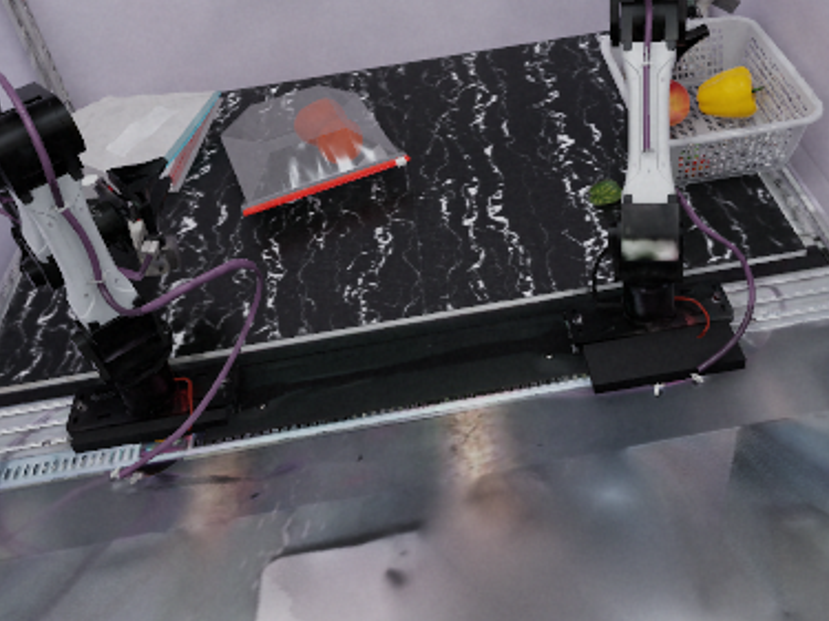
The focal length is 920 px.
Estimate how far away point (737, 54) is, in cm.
157.0
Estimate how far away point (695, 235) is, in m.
1.28
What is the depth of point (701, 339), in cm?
110.2
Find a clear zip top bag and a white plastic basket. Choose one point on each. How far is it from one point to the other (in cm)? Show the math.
Clear zip top bag: pixel (308, 164), depth ≈ 142.2 cm
White plastic basket: pixel (730, 32), depth ≈ 156.3 cm
Offset across the image ≈ 72.6 cm
Depth offset = 156.3 - 142.2 = 14.1 cm
Straight-line distance = √(offset across the image² + depth offset²) = √(72.6² + 14.1²) = 74.0 cm
